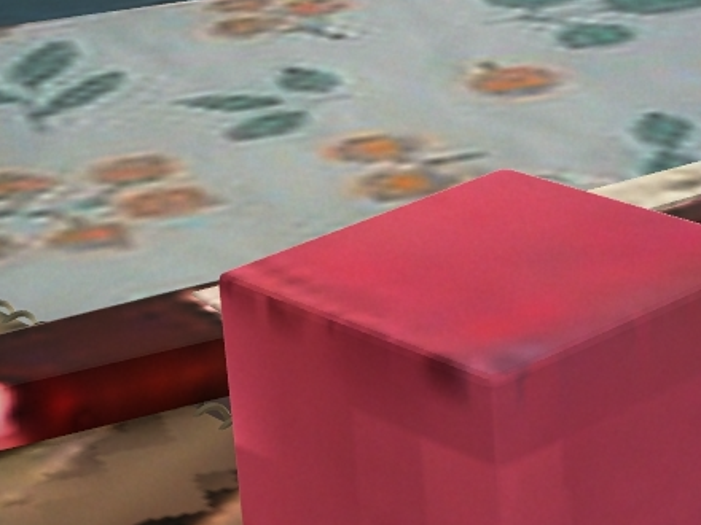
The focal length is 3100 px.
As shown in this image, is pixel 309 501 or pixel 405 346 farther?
pixel 309 501

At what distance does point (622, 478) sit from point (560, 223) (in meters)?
0.054

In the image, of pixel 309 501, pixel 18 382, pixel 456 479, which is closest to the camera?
pixel 456 479

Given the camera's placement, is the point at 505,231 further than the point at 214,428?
No

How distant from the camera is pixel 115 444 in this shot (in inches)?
25.25

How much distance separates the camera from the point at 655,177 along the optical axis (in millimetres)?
739

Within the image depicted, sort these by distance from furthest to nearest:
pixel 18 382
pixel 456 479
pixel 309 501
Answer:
1. pixel 18 382
2. pixel 309 501
3. pixel 456 479

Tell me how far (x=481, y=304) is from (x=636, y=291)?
0.026m

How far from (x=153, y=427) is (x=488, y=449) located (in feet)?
0.535

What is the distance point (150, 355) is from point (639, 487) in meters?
0.157

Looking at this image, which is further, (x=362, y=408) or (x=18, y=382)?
(x=18, y=382)

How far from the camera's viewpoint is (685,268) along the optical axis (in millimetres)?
528

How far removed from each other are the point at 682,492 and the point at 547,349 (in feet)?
0.151

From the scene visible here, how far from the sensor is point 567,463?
1.668 feet

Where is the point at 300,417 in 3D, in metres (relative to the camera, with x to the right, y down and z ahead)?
(-0.009, 0.027, 0.533)

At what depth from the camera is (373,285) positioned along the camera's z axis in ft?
1.739

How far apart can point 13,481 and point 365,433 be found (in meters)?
0.130

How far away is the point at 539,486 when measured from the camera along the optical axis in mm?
505

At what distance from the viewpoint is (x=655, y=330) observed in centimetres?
51.5

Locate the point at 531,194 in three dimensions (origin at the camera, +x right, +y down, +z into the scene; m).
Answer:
(0.033, -0.012, 0.564)

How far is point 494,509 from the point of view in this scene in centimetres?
50.2

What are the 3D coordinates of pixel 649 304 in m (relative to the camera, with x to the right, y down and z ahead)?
(0.050, 0.007, 0.515)

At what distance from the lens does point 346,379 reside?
520 millimetres
